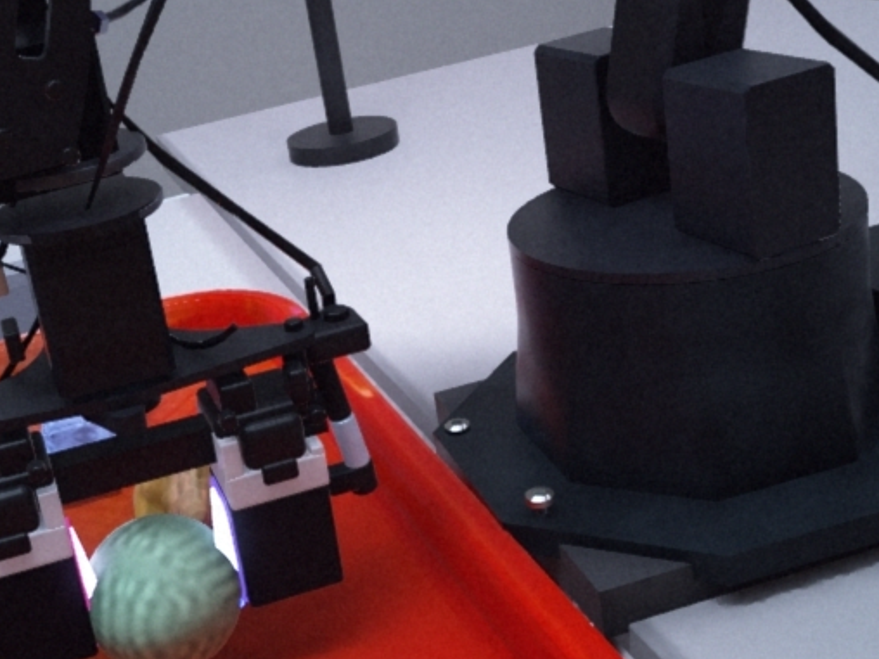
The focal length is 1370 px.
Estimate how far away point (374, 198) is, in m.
0.75
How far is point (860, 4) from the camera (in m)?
0.98
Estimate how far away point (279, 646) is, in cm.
37.8
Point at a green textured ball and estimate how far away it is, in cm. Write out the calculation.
Pixel: (179, 569)
Edge pixels: (92, 595), (241, 595)
Span in pixels = 241 − 92 = 149 px
Actual span ≈ 3.8 cm
Distance from the camera = focal length × actual span ÷ span in pixels = 1370 × 3.8 ÷ 149 = 34.9 cm
